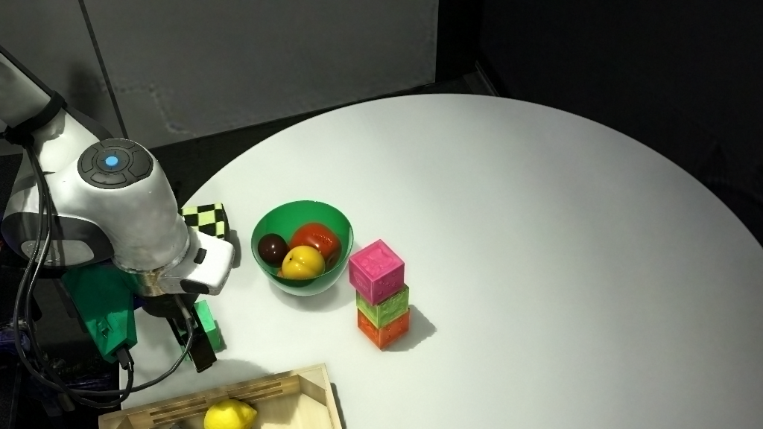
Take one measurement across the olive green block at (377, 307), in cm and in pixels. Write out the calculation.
Real span ≈ 6.9 cm
Edges: (360, 310), (408, 303)
Span in pixels = sqrt((408 - 360)^2 + (310 - 303)^2) = 49 px
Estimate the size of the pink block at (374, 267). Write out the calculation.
Real span ≈ 7.5 cm
Edges: (362, 248), (391, 294)
Span in pixels = sqrt((391 - 362)^2 + (294 - 248)^2) = 54 px
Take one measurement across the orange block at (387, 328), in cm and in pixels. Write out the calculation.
Real span ≈ 7.2 cm
Edges: (360, 328), (409, 328)
Span in pixels = 409 - 360 = 49 px
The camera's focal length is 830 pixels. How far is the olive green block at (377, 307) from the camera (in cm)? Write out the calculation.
Distance = focal length * real span / span in pixels = 830 * 6.9 / 49 = 116.9 cm
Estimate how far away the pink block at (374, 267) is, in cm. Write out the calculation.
Distance = focal length * real span / span in pixels = 830 * 7.5 / 54 = 115.3 cm
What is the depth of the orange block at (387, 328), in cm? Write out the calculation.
Distance = focal length * real span / span in pixels = 830 * 7.2 / 49 = 122.0 cm
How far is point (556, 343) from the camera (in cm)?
120.5
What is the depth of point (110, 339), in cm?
90.3
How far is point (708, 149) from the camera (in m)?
1.62
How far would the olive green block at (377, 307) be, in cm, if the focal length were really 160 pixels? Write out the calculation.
Distance = focal length * real span / span in pixels = 160 * 6.9 / 49 = 22.5 cm
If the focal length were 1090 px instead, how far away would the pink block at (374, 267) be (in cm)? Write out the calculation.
Distance = focal length * real span / span in pixels = 1090 * 7.5 / 54 = 151.4 cm
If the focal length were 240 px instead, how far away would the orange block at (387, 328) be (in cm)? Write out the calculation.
Distance = focal length * real span / span in pixels = 240 * 7.2 / 49 = 35.3 cm
